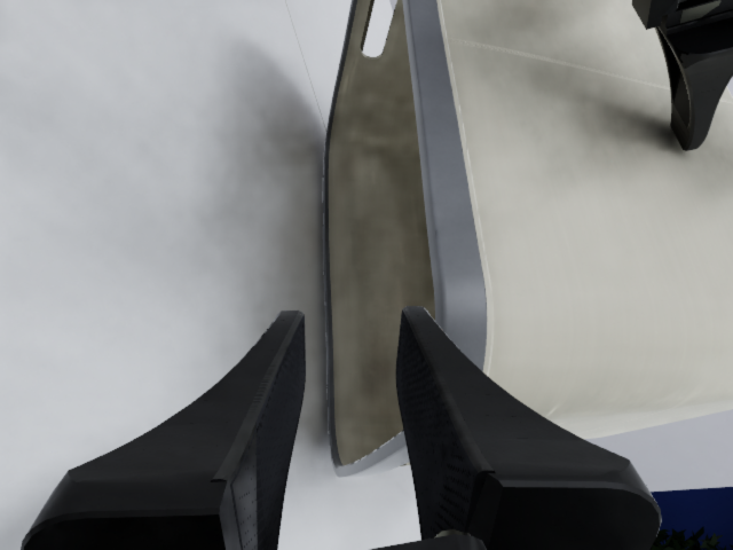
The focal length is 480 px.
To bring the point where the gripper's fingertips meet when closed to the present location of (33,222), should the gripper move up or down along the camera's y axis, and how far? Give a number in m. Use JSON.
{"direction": "up", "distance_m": 0.038}

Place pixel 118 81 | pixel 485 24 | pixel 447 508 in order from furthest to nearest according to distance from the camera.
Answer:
1. pixel 118 81
2. pixel 485 24
3. pixel 447 508

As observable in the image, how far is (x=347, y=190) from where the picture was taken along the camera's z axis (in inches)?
18.61

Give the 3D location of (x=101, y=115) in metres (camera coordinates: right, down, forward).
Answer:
(-0.138, -0.083, 0.247)

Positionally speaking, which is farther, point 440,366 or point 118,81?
point 118,81

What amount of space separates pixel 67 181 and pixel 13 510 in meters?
0.137

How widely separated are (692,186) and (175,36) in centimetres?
32.1

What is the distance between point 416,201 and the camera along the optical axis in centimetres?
48.2

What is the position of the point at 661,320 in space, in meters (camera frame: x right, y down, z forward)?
(0.115, 0.018, 0.185)

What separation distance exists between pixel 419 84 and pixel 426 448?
156 millimetres

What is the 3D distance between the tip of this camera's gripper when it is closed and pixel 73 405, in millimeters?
141

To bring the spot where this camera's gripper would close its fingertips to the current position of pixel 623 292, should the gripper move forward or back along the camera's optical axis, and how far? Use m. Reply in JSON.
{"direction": "forward", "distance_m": 0.054}

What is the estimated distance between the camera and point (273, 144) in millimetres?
406

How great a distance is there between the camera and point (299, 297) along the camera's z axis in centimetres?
38.4

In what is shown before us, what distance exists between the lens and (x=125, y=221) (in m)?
0.244

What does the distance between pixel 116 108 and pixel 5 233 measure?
100 millimetres

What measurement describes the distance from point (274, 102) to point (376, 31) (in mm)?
520

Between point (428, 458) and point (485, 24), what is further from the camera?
point (485, 24)

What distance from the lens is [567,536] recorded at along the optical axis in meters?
0.060

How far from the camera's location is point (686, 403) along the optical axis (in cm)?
20.8

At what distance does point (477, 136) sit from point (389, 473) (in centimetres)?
36.0

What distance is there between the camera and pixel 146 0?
0.987 ft

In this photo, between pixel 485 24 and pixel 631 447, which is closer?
pixel 485 24

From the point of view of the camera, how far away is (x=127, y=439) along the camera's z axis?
216mm

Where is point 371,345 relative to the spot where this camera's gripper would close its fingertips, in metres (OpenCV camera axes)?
(0.008, 0.043, 0.277)

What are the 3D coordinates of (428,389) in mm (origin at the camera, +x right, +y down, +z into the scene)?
(12, 22, 93)

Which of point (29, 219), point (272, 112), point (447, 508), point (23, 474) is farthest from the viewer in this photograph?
point (272, 112)
